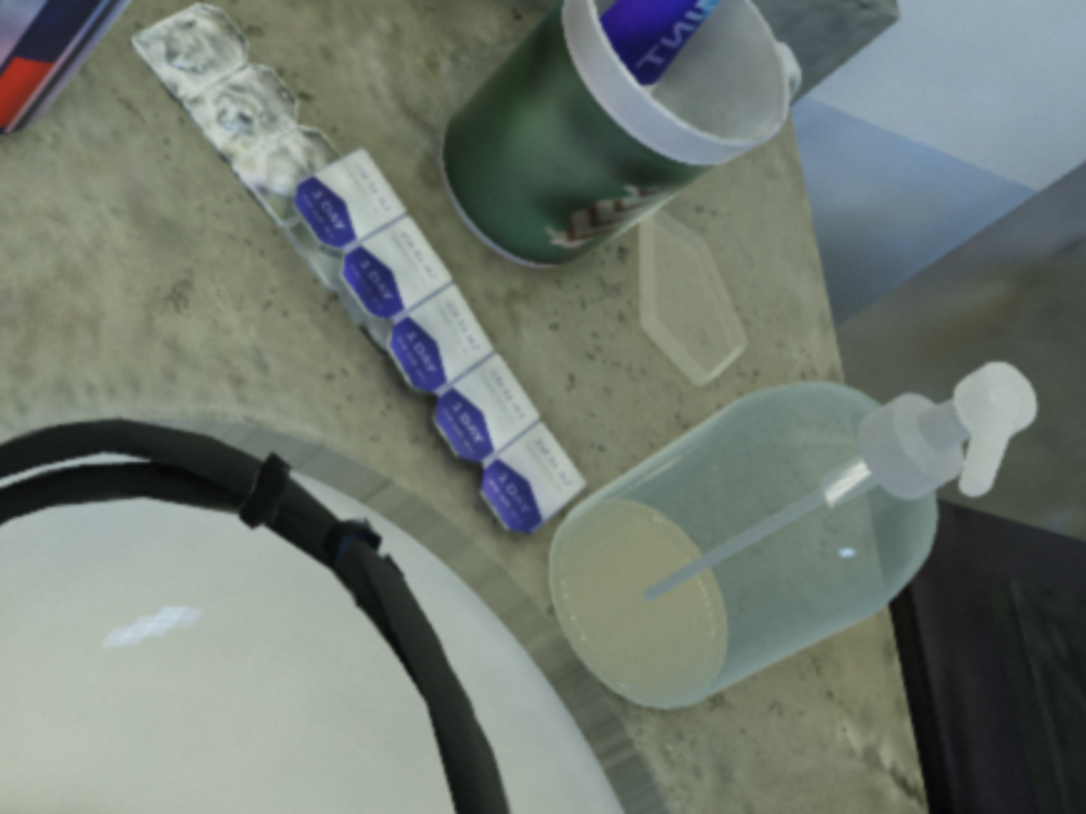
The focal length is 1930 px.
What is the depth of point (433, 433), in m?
0.664
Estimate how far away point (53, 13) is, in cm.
57.5
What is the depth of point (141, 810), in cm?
67.4
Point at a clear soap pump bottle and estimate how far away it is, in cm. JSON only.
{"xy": [722, 588], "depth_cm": 59.0}
